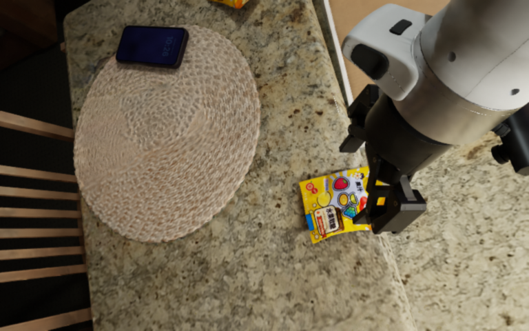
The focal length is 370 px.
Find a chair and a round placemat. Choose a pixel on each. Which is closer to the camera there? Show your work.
Chair: pixel (16, 211), depth ≈ 80.0 cm
Round placemat: pixel (160, 186), depth ≈ 61.0 cm
Comparison: 61.0 < 80.0
Answer: round placemat
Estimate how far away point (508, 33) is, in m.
0.20
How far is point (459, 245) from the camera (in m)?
0.55
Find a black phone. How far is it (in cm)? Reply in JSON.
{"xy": [163, 49], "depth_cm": 64.4}
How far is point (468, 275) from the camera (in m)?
0.54
